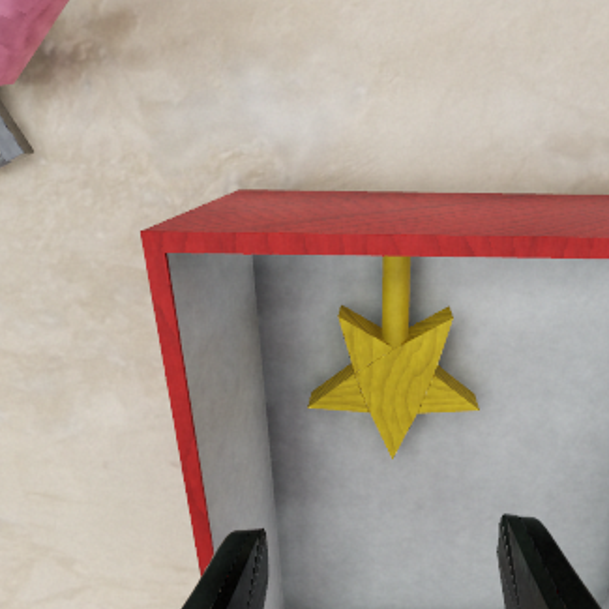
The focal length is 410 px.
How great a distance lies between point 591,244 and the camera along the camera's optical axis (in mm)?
80

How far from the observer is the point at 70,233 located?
0.180 m

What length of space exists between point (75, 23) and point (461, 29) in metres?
0.128

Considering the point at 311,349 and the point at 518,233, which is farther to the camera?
the point at 311,349

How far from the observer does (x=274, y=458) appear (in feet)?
0.654

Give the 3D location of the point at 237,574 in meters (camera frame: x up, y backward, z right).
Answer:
(-0.042, -0.075, -0.008)

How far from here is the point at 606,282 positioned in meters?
0.136

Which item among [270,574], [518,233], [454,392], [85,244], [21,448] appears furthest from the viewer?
[21,448]

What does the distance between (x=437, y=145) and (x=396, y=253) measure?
0.228ft

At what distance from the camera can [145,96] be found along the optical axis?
0.496ft

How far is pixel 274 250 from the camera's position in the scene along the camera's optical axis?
3.78 inches

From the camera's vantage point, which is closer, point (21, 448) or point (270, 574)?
point (270, 574)

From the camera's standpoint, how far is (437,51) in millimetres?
123

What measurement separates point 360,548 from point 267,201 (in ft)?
0.574

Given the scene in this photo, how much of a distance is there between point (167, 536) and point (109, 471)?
0.152 feet

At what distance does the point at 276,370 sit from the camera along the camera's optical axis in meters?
0.180

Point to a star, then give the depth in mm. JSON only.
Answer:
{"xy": [407, 371], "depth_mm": 156}

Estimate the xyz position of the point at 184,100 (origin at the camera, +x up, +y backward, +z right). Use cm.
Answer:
(7.3, -14.9, -3.9)
